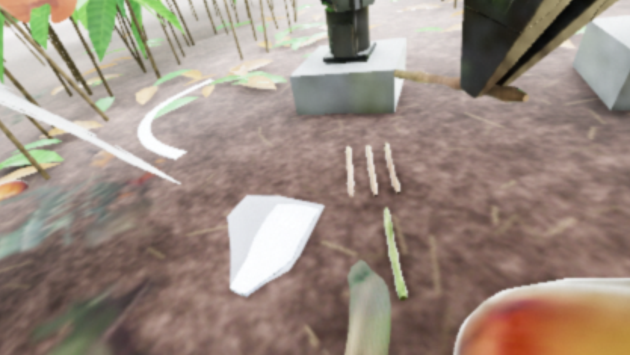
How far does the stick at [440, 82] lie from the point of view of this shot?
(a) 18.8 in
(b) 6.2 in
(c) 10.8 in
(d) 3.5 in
(b) 6.2 in
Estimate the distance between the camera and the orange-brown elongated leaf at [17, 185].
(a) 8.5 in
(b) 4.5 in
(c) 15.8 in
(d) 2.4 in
(c) 15.8 in
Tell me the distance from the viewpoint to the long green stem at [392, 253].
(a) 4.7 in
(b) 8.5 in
(b) 8.5 in
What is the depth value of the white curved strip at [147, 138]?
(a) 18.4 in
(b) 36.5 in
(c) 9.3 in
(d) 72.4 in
(a) 18.4 in
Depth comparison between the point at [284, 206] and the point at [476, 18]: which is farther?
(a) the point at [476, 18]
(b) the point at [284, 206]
(b) the point at [284, 206]
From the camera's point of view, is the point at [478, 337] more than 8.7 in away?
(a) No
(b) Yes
(a) No
